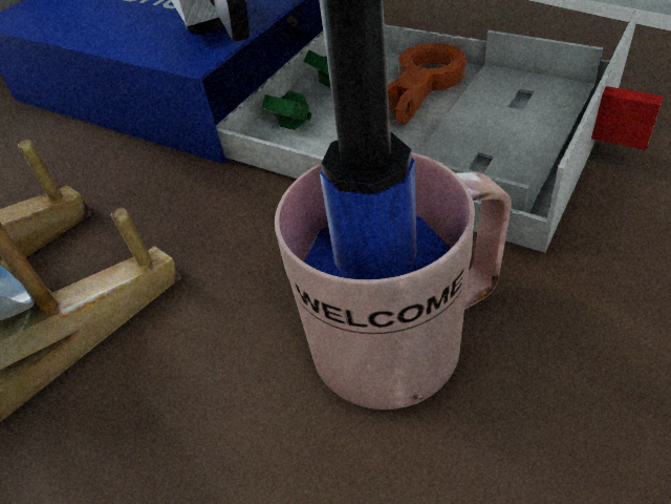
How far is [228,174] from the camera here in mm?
430

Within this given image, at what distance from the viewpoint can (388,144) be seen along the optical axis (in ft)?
0.711

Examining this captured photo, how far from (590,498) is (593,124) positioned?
220 millimetres

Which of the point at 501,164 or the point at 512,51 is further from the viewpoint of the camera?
the point at 512,51

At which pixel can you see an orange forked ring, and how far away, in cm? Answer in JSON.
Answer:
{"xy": [411, 85], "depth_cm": 44.2}

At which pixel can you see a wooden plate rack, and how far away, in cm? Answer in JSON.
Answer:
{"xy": [53, 315], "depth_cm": 30.1}

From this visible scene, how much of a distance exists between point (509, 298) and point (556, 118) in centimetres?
16.0

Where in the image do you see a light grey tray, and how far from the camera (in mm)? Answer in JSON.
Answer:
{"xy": [562, 74], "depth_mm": 444}

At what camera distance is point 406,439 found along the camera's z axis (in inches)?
10.81

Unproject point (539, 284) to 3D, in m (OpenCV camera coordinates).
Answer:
(0.113, 0.018, 0.328)

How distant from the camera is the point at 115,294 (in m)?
0.326

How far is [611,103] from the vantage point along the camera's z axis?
0.352 m

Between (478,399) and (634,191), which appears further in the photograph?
(634,191)

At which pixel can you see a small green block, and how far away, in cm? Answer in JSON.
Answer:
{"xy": [294, 103], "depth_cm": 42.3}

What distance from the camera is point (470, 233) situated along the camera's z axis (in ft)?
0.750

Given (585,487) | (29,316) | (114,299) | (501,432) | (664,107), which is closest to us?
(585,487)

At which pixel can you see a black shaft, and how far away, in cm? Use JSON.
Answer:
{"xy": [349, 41], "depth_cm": 18.2}

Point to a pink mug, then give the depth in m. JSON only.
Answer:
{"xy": [375, 326], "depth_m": 0.233}

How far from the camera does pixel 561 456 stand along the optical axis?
10.28 inches

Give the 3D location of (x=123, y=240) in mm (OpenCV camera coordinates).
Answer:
(-141, -7, 393)

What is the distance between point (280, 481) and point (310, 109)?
29.1 centimetres

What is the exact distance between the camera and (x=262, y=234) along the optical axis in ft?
1.253

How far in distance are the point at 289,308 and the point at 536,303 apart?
0.135 metres
